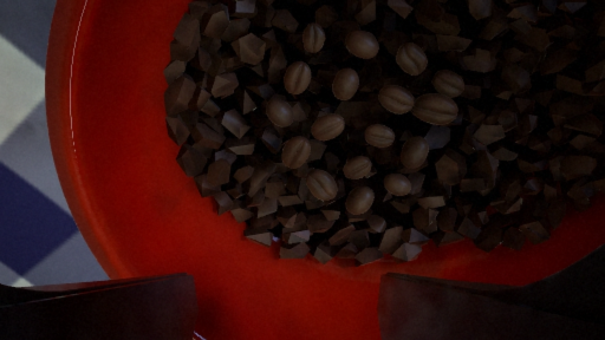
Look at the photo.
<question>Is my end effector aligned on the surface at (98, 18) inside 1.8 inches? Return a boolean.</question>
<answer>False</answer>
<question>hand lined up w/ the coffee bean at (416, 158) to within 0.9 inches? Return a boolean.</question>
<answer>False</answer>
<question>Q: lateral offset of the surface at (512, 77) from the end effector's fingertips. (Unit: inches)</question>
<answer>I'd say 2.4 inches to the right.</answer>
<question>Is the surface at (156, 6) positioned to the left or right of the gripper in this frame?</question>
<answer>My answer: left.</answer>
<question>Is the gripper going to be short of the coffee bean at (416, 158) even after moving 1 inch in the direction it points? Return a boolean.</question>
<answer>True</answer>
